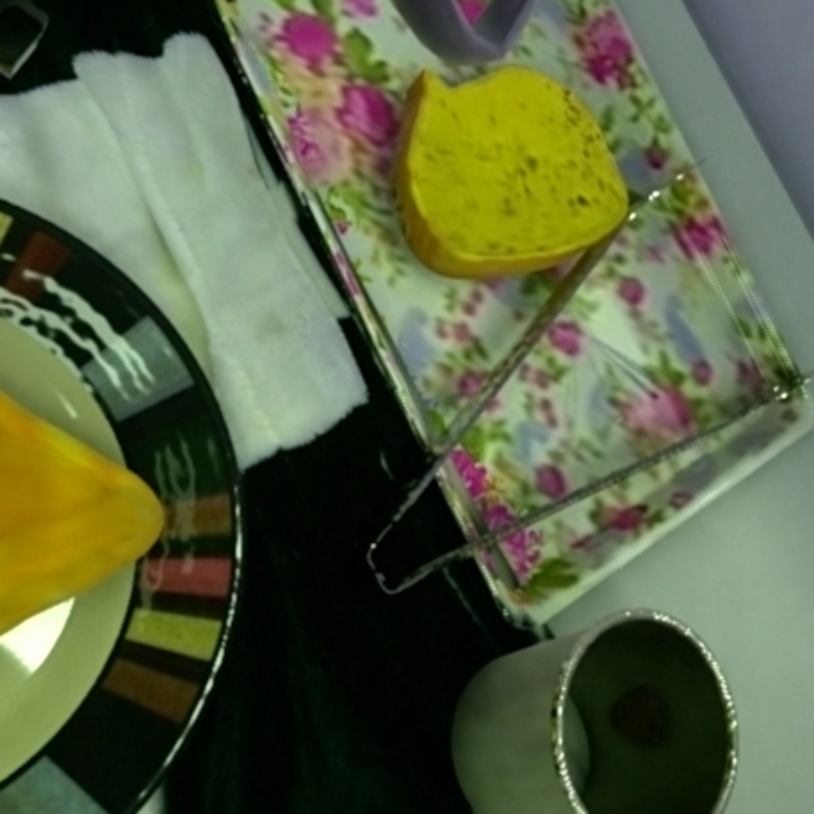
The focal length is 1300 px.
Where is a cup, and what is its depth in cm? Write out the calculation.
Pixel: (510, 740)
Opposite edges: (470, 804), (733, 701)
Apparent span = √((733 - 470)² + (804 - 701)²) = 282 px
Real span ≈ 9.9 cm
Distance from the camera = focal length × real span / apparent span = 1300 × 9.9 / 282 = 45.6 cm
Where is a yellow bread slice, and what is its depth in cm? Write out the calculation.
Pixel: (488, 187)
Opposite edges: (503, 66), (512, 276)
Apparent span = √((512 - 503)² + (276 - 66)²) = 210 px
Real span ≈ 9.4 cm
Distance from the camera = focal length × real span / apparent span = 1300 × 9.4 / 210 = 58.2 cm
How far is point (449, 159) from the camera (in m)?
0.537
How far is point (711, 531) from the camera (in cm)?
59.8
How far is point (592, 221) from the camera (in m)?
0.574
